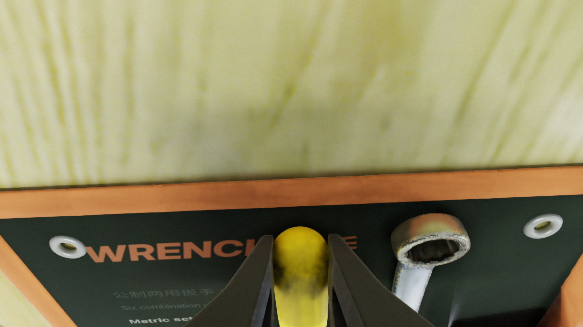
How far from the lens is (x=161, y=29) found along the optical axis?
81 millimetres

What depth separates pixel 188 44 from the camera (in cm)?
8.3

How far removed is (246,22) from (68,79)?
0.144ft

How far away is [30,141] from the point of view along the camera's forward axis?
100 mm

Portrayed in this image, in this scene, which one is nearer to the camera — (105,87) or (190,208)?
(105,87)

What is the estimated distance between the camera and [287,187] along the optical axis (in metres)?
0.106

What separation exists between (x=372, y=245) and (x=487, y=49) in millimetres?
68

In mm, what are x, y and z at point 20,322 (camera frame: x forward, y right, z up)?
(158, -112, -66)

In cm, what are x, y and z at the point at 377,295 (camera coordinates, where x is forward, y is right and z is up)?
(7.3, 1.7, -2.5)

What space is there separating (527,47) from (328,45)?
0.044 metres

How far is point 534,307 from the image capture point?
0.490 ft

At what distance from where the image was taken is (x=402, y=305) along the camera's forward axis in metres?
0.069

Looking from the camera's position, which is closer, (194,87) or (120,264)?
(194,87)

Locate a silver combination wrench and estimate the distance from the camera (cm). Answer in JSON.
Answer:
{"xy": [411, 263], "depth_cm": 11.5}

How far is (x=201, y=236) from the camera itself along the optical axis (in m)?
0.121

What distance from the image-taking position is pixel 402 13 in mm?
79

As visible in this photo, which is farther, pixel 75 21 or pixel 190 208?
pixel 190 208

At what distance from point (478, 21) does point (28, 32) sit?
9.5 cm
